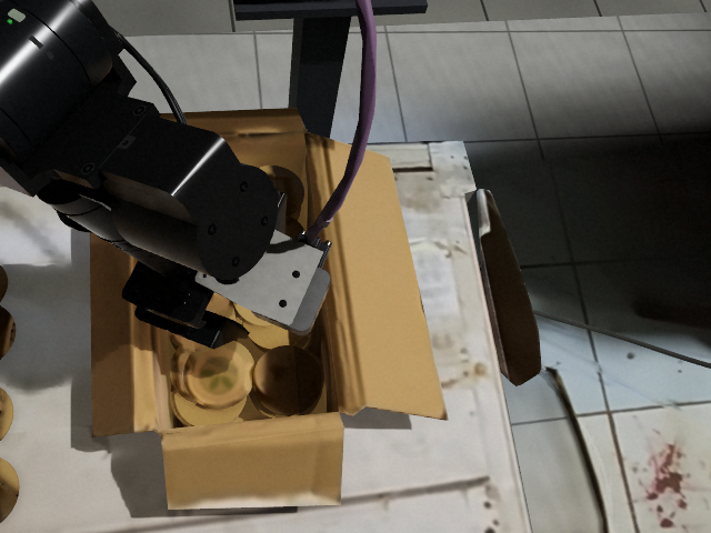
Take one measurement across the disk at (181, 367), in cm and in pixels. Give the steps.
Physical size ≈ 4.1 cm
Edge pixels: (179, 346), (184, 398)
Apparent size = √((184 - 179)² + (398 - 346)²) = 52 px
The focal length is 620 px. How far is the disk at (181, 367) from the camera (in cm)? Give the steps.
Depth = focal length × physical size / apparent size = 620 × 4.1 / 52 = 48.9 cm
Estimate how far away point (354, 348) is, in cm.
46.0
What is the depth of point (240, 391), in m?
0.480
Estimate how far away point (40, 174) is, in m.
0.291
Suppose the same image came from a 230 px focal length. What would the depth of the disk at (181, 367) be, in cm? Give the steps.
Depth = focal length × physical size / apparent size = 230 × 4.1 / 52 = 18.1 cm
